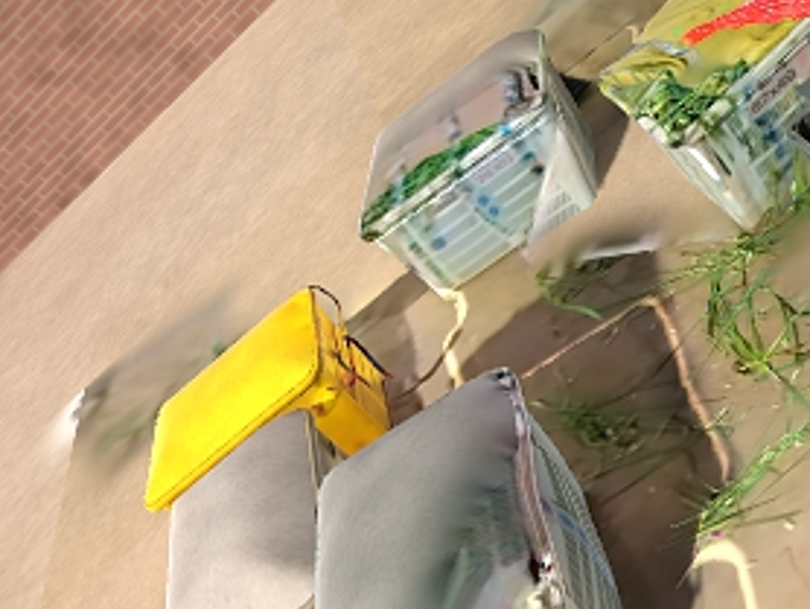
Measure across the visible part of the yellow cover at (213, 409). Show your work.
True size: about 59.6 cm
Edge pixels: (152, 462), (311, 325)
Apparent size = sqrt((311 - 152)^2 + (462 - 325)^2) = 210 px
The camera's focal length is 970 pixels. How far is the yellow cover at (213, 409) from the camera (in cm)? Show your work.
Depth = focal length * true size / apparent size = 970 * 59.6 / 210 = 275.3 cm
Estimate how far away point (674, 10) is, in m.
2.266
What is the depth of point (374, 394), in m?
2.782
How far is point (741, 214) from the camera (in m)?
2.223
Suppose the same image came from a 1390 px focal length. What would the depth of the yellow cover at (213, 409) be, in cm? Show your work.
Depth = focal length * true size / apparent size = 1390 * 59.6 / 210 = 394.5 cm
